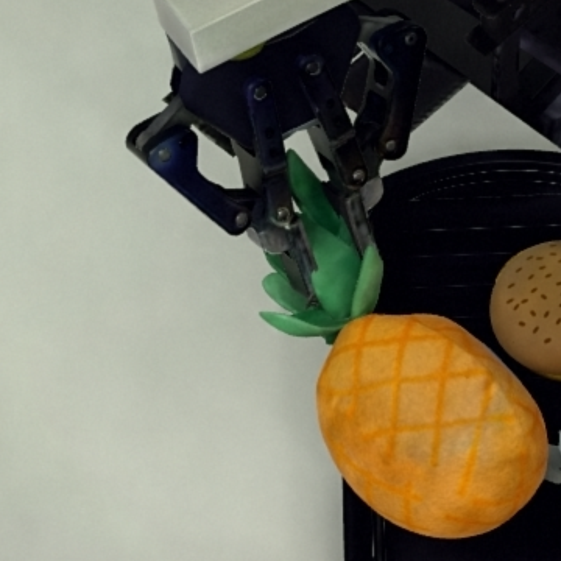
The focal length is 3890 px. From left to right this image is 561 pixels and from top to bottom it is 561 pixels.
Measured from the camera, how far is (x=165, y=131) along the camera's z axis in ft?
5.230

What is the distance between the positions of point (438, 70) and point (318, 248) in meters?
0.249

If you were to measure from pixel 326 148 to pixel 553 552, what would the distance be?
218 mm

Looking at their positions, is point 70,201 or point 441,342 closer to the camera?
point 441,342

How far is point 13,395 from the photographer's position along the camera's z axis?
1.777 meters

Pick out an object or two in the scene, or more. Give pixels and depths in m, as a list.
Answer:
- pineapple plush toy (423, 405): 1.596 m
- hamburger toy (543, 301): 1.750 m

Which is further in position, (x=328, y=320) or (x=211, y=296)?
(x=211, y=296)

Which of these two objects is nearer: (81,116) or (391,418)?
(391,418)

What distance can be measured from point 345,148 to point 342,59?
38 mm

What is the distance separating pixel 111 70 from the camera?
1.879 metres

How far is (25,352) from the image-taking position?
1.790 m

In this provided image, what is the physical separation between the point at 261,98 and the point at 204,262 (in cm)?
22.8

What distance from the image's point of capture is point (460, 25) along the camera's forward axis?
2850 millimetres

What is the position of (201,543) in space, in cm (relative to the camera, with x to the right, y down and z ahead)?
(-3.5, 11.6, 172.6)

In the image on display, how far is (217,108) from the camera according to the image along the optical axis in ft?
5.238

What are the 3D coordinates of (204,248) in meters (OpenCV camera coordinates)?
(-0.035, -0.015, 1.816)

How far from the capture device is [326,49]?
5.274 ft

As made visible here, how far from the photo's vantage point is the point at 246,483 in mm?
1742
